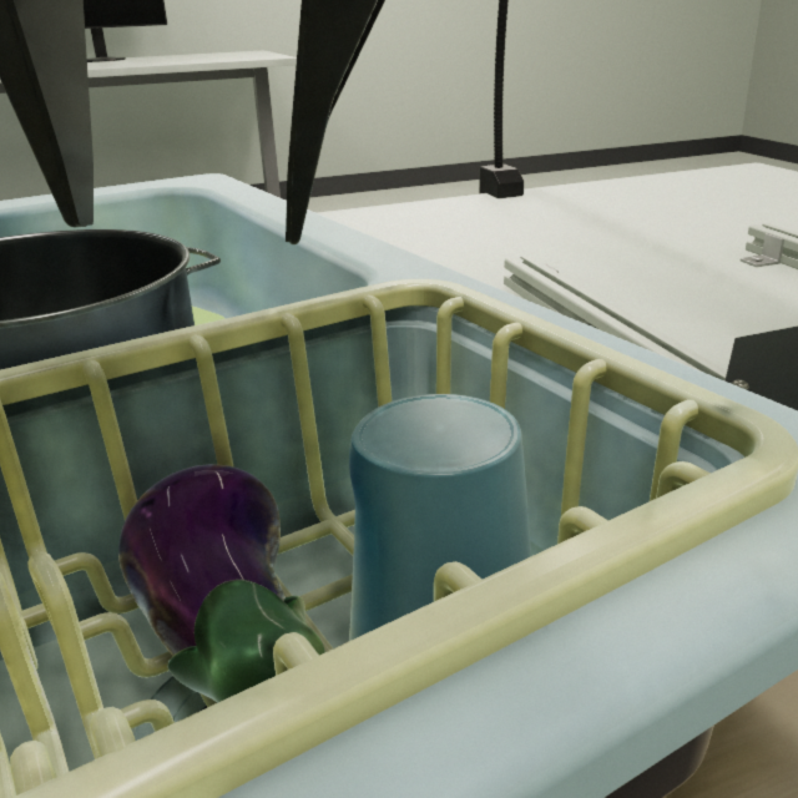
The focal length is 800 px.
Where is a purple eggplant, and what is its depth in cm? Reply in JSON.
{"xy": [203, 574], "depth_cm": 16.2}
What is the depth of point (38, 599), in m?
0.20
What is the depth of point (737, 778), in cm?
18.9
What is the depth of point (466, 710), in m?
0.10
